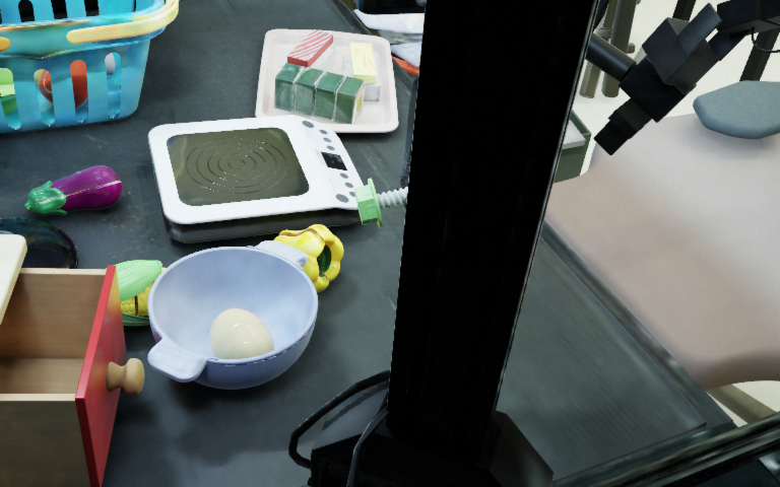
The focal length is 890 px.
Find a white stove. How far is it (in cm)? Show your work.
Pixel: (300, 161)
Opposite edges: (156, 186), (353, 163)
Apparent span = √((353 - 156)² + (186 - 163)²) = 198 px
Actual span ≈ 18.6 cm
Distance = focal length × actual span / apparent span = 890 × 18.6 / 198 = 83.6 cm
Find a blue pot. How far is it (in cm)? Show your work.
Pixel: (189, 279)
Opposite edges: (148, 315), (316, 315)
Apparent span = 316 - 148 = 168 px
Actual span ≈ 12.0 cm
Distance = focal length × actual span / apparent span = 890 × 12.0 / 168 = 63.6 cm
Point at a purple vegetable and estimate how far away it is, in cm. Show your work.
Pixel: (54, 190)
Opposite edges: (28, 195), (114, 171)
Apparent span = √((114 - 28)² + (195 - 171)²) = 89 px
Actual span ≈ 7.3 cm
Distance = focal length × actual span / apparent span = 890 × 7.3 / 89 = 73.0 cm
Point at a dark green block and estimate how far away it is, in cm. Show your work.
Pixel: (287, 76)
Opposite edges: (280, 109), (292, 64)
Apparent span = √((292 - 280)² + (109 - 64)²) = 47 px
Actual span ≈ 5.0 cm
Distance = focal length × actual span / apparent span = 890 × 5.0 / 47 = 94.7 cm
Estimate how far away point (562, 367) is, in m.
0.696
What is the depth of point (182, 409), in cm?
62.4
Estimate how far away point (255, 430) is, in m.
0.617
